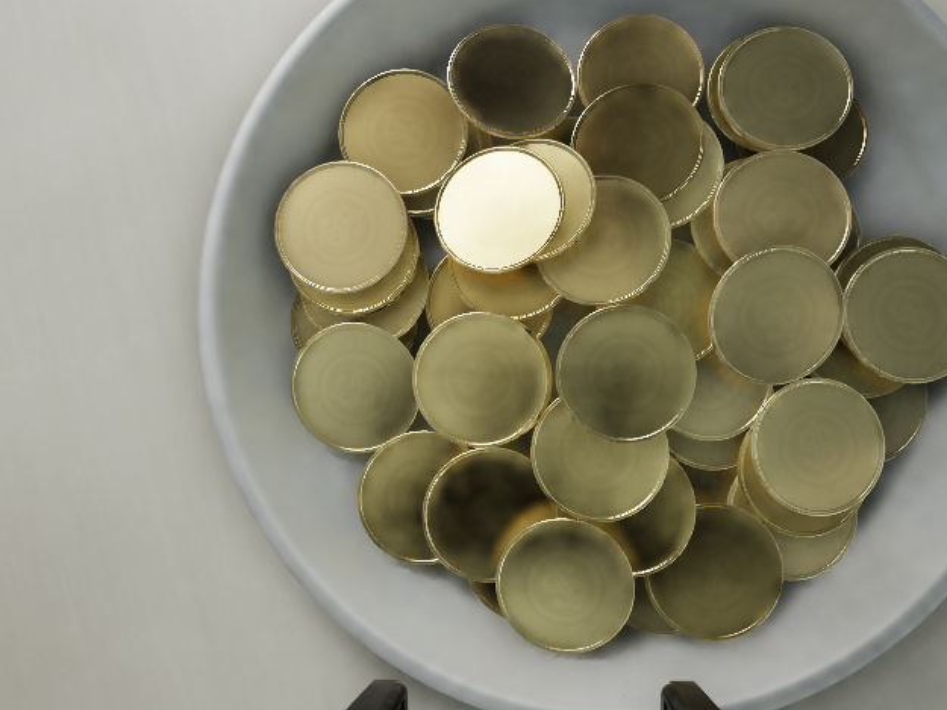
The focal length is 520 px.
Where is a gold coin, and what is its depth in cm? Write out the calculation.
Position in the image: (706, 454)
Opposite edges: (668, 450), (739, 448)
Span in pixels = √((739 − 668)² + (450 − 448)²) = 71 px
Physical span ≈ 1.8 cm
Distance from the camera = focal length × physical span ÷ span in pixels = 520 × 1.8 ÷ 71 = 13.2 cm
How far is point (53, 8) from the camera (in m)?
0.148
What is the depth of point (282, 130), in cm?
13.0
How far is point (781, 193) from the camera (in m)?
0.129
